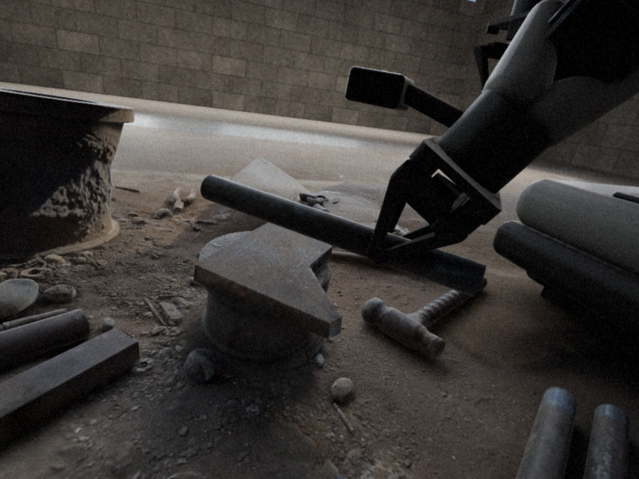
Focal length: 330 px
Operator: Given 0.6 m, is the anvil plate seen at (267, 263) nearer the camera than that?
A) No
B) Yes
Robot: B
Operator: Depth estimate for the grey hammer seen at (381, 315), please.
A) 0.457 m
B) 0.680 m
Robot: A
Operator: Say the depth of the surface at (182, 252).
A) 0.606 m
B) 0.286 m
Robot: A
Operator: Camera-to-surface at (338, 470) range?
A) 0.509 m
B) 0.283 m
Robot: B
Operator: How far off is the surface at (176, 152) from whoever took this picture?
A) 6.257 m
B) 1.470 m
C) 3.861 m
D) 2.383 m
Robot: B
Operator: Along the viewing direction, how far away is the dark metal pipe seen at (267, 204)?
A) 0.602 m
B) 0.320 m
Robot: B
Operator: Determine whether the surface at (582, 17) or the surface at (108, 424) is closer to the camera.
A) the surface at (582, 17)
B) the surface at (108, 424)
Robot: A
